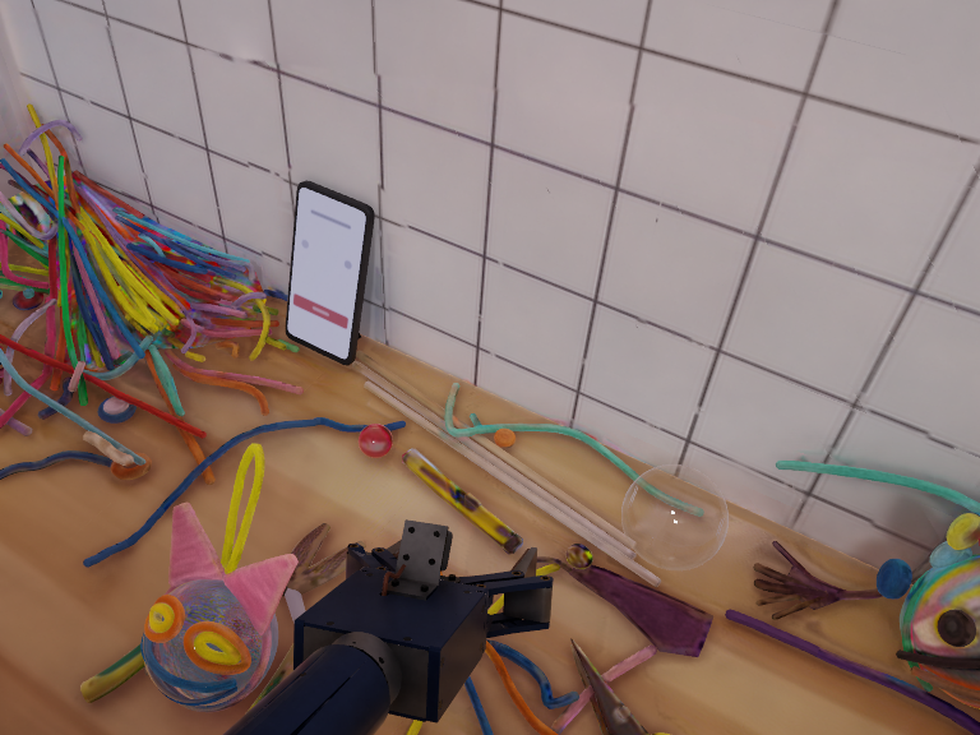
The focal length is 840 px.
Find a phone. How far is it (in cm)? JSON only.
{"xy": [346, 231], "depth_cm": 73.0}
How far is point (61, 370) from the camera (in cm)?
75.6
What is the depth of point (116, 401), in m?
0.735
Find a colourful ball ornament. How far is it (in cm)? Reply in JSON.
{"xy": [928, 606], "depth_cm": 55.5}
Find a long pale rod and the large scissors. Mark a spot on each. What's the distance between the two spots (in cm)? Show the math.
Long pale rod: at (556, 503), depth ≈ 68.5 cm
Large scissors: at (614, 707), depth ≈ 56.5 cm
Offset in the image plane ≈ 12.1 cm
Depth offset = 68.5 − 56.5 = 12.0 cm
Straight-line distance = √(offset in the image plane² + depth offset²) = √(12.1² + 12.0²) = 17.0 cm
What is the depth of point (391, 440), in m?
0.709
